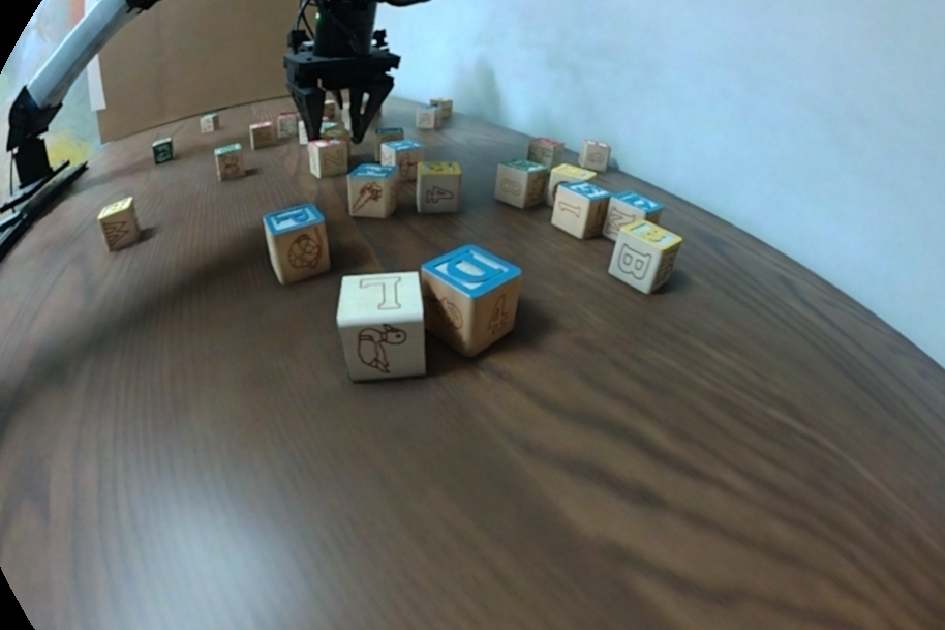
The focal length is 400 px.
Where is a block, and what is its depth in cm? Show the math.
Position in the image: (579, 217)
Edge pixels: (555, 202), (605, 216)
Size in the image = √((605 - 555)² + (216 - 202)²) = 52 px
Physical size ≈ 3.7 cm
Distance from the camera = focal length · physical size / size in the image = 400 · 3.7 / 52 = 28.5 cm
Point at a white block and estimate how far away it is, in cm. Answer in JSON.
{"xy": [380, 326], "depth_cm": 13.0}
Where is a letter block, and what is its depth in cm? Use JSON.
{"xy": [475, 320], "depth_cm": 15.1}
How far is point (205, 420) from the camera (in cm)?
11.4
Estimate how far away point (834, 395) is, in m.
0.17
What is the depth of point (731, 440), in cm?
14.3
